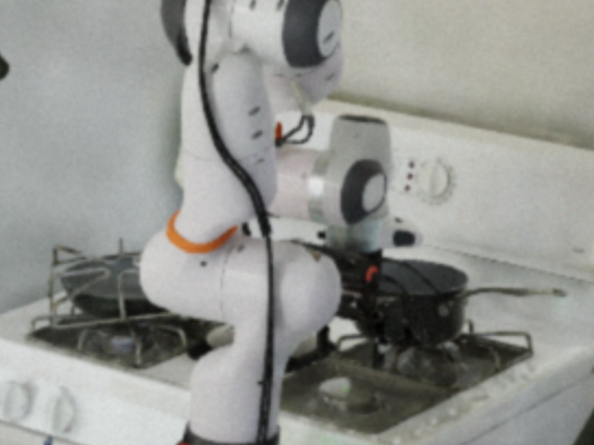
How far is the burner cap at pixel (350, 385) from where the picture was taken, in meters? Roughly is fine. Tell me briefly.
3.4 metres, roughly.

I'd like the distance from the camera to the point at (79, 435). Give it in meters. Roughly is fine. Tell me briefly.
Maybe 3.5 metres.

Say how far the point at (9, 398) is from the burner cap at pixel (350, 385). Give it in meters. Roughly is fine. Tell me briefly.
Somewhere around 0.5 metres.

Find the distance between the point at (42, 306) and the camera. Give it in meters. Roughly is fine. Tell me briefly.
The camera is 3.7 metres from the point at (42, 306).

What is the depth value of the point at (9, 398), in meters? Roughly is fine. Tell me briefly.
3.5 metres, roughly.

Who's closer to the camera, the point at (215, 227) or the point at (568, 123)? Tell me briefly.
The nearer one is the point at (215, 227).

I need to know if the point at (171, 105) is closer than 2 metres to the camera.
No

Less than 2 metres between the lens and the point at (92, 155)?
No

